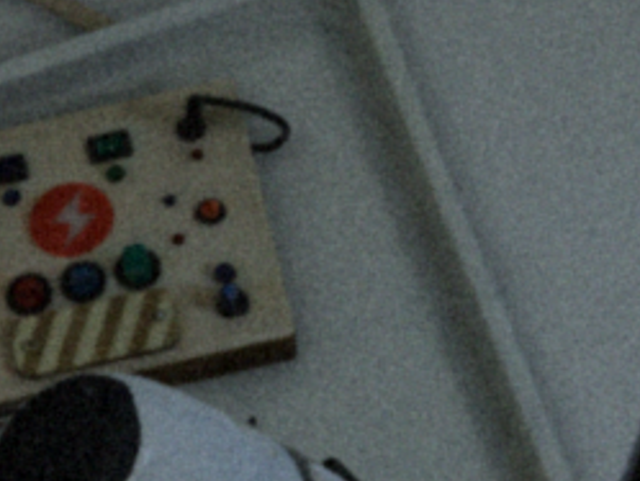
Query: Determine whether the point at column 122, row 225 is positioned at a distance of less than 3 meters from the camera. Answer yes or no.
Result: Yes
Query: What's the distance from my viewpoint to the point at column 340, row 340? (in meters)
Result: 2.17
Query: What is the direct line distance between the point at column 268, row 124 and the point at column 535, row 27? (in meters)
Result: 0.15
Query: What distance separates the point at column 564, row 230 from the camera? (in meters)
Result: 2.19
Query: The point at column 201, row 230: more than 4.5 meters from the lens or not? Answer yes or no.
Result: No
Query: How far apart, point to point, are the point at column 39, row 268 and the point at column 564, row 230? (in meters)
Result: 0.27
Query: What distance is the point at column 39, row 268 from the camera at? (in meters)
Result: 2.16
